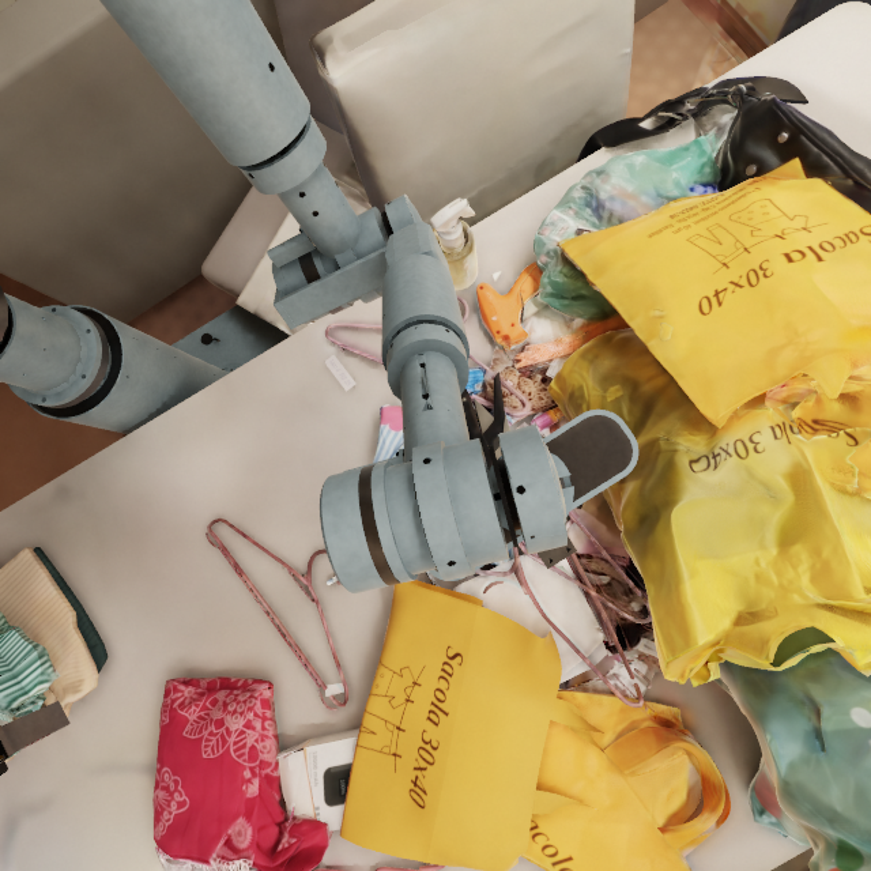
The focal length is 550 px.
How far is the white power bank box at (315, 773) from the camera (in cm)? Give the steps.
True size ≈ 9.4 cm
Opposite edges: (279, 767), (348, 780)
Apparent size = √((348 - 279)² + (780 - 767)²) = 70 px
Depth = focal length × true size / apparent size = 550 × 9.4 / 70 = 73.9 cm
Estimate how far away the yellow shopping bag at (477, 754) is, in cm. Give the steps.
True size ≈ 29.2 cm
Opposite edges: (451, 866), (510, 619)
Apparent size = √((510 - 451)² + (866 - 619)²) = 254 px
Depth = focal length × true size / apparent size = 550 × 29.2 / 254 = 63.2 cm
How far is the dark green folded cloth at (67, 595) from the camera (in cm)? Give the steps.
True size ≈ 18.7 cm
Opposite edges: (45, 554), (104, 664)
Apparent size = √((104 - 45)² + (664 - 554)²) = 125 px
Depth = focal length × true size / apparent size = 550 × 18.7 / 125 = 82.3 cm
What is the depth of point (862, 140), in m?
0.755
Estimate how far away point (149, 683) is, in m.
0.764
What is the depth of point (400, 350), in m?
0.301
